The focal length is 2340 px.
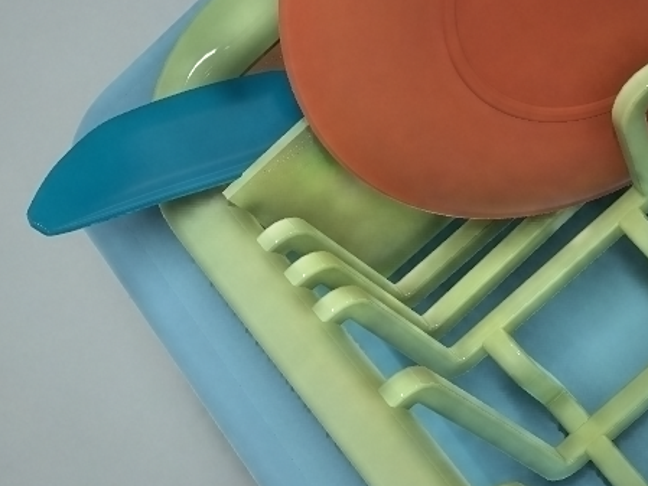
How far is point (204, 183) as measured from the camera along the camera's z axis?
36.8 cm

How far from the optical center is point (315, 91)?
1.164ft

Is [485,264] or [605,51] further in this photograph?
[485,264]

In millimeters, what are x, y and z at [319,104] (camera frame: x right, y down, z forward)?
(-1, -21, 356)

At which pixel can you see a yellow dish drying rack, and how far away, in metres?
(384, 436), 0.344 metres

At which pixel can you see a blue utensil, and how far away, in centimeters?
(192, 136), 37.1 centimeters

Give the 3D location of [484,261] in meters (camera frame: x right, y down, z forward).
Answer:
(0.027, 0.003, 0.394)

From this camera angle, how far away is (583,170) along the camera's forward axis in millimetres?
379

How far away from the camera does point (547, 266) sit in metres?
0.39

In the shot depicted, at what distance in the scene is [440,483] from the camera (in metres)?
0.34

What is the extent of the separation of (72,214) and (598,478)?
0.10 meters

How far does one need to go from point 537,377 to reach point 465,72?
2.36 inches

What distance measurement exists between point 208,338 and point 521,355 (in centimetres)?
5.3

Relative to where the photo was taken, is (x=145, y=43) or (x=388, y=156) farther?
(x=145, y=43)

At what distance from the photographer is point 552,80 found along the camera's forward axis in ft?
1.20

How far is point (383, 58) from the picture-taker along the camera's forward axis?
1.147 feet

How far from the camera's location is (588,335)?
0.41m

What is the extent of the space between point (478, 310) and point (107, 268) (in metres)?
0.12

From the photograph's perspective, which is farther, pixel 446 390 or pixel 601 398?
pixel 601 398
